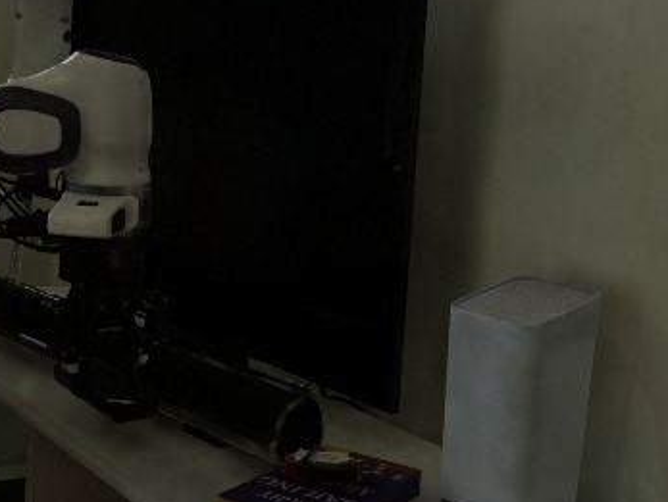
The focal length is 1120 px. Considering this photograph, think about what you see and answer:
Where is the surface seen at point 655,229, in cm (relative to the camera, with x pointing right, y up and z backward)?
(28.7, 2.0, -102.7)

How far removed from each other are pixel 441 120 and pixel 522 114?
0.408 feet

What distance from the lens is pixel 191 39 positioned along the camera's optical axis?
146.4 centimetres

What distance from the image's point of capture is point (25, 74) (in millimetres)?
1179

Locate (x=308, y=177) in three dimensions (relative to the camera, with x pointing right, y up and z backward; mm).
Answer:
(-29, 85, -1291)

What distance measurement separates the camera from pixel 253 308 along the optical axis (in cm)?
137.5

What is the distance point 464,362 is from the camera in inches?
40.57

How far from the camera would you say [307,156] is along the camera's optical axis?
1.292 meters

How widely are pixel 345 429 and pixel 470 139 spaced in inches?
13.82

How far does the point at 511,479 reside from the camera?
1001 mm

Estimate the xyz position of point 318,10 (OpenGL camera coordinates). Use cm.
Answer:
(-1.8, 27.4, -126.2)

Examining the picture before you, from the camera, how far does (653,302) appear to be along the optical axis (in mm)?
1031

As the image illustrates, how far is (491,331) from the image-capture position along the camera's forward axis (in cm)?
100.4

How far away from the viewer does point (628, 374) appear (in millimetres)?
1056
